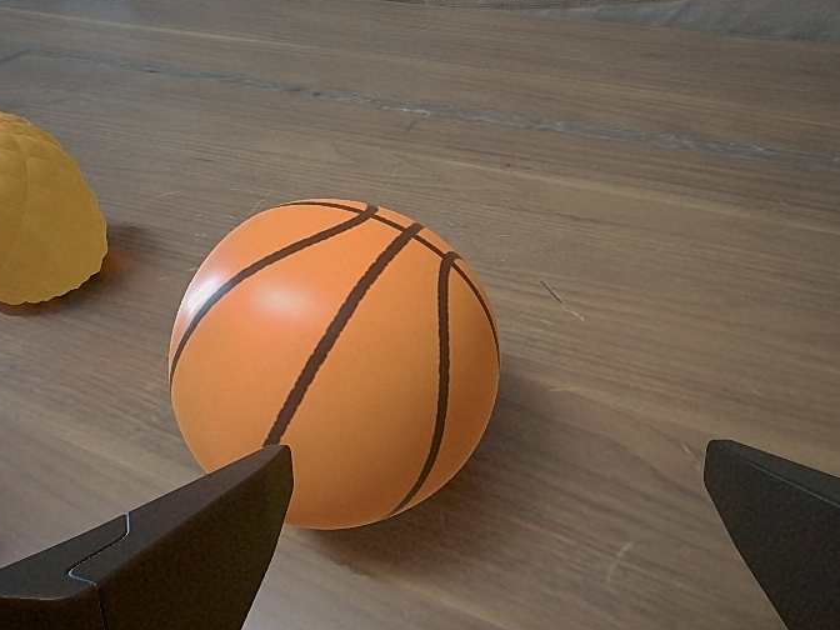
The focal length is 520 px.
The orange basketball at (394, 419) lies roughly 46 mm from the fingertips.
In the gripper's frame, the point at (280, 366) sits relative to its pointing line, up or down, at 11 mm up.
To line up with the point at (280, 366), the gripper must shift left.
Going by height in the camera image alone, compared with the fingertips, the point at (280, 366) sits higher.
